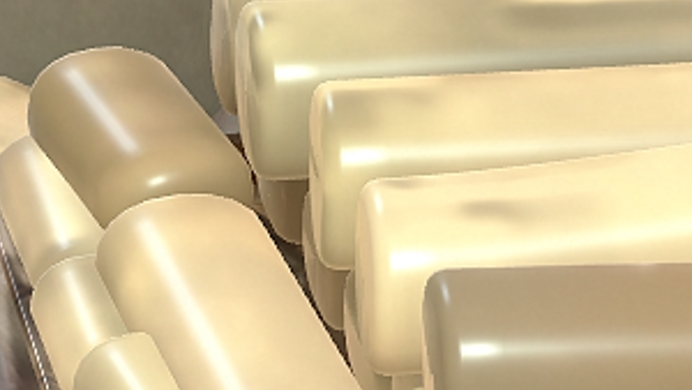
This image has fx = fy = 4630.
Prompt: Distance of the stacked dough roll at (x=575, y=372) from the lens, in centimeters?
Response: 114 centimetres

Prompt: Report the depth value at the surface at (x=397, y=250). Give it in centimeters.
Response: 119 centimetres

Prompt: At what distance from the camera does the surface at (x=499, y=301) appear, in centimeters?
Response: 115 centimetres

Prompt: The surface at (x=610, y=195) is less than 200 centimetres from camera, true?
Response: yes

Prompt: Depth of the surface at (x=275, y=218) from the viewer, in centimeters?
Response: 137 centimetres

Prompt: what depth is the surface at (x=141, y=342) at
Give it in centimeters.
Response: 124 centimetres

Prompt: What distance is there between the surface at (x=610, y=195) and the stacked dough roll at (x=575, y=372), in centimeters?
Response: 8 centimetres

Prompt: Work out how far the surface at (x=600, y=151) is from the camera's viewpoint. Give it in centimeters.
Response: 125 centimetres

